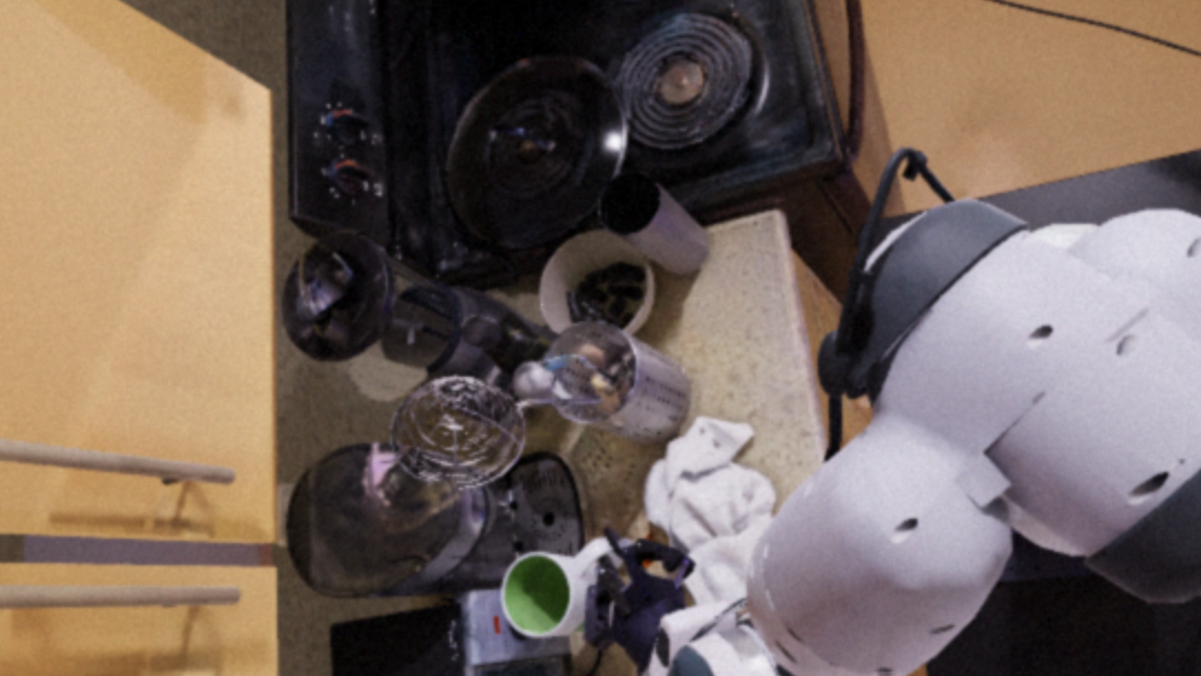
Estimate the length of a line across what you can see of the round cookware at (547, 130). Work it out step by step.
True span: about 29.0 cm
Endpoints: (482, 243), (588, 62)
Apparent span = sqrt((588 - 482)^2 + (243 - 62)^2) = 210 px
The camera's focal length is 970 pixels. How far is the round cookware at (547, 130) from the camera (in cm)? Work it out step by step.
Distance = focal length * true span / apparent span = 970 * 29.0 / 210 = 134.0 cm
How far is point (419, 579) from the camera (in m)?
1.028
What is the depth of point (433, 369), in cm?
124.1
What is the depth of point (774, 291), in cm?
122.2
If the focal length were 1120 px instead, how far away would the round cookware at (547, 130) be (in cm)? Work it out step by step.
Distance = focal length * true span / apparent span = 1120 * 29.0 / 210 = 154.7 cm
